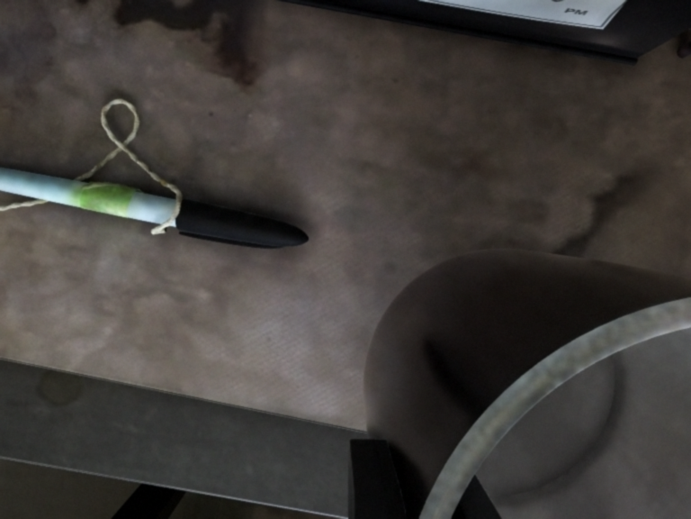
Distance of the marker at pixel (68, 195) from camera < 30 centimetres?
Yes.
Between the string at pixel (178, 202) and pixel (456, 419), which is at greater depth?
string at pixel (178, 202)
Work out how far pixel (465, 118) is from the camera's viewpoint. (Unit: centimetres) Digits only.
19.1
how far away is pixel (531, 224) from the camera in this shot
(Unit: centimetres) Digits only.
19.2
